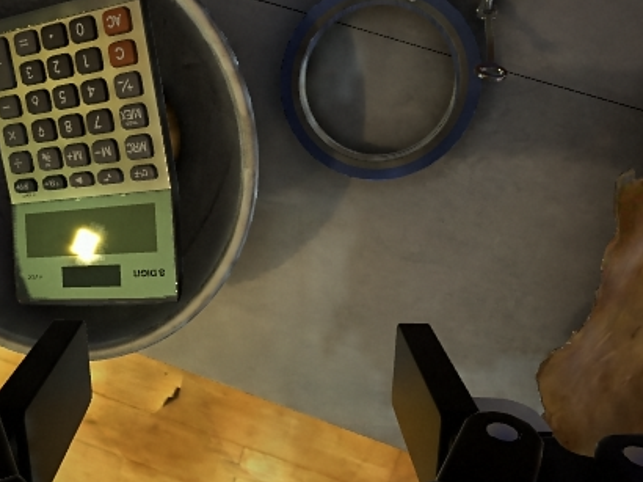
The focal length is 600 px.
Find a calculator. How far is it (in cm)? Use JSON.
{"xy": [126, 212], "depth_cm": 28.3}
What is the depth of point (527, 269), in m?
0.318
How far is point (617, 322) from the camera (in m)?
0.286
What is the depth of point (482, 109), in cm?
30.3
